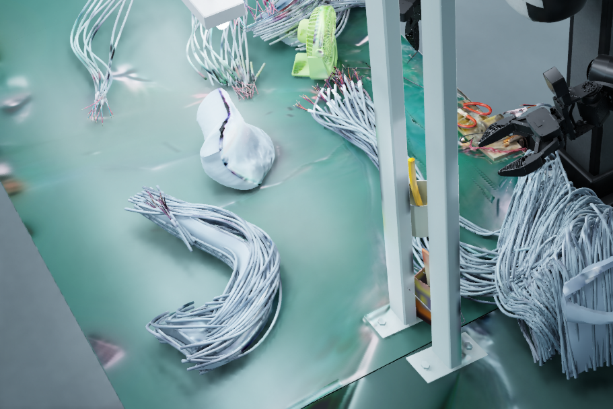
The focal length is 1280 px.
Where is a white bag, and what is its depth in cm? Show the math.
Location: (237, 149)
Opposite edges: (197, 112), (262, 180)
Size in the image = √((262 - 197)² + (180 - 112)²) = 94 px
True size ≈ 22.7 cm
Distance from the camera = focal length × true size / size in the image = 1280 × 22.7 / 94 = 309.1 cm
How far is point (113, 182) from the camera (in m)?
3.079
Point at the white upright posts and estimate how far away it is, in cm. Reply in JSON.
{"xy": [445, 250], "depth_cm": 236.6}
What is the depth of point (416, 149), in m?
3.089
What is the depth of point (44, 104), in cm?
331.2
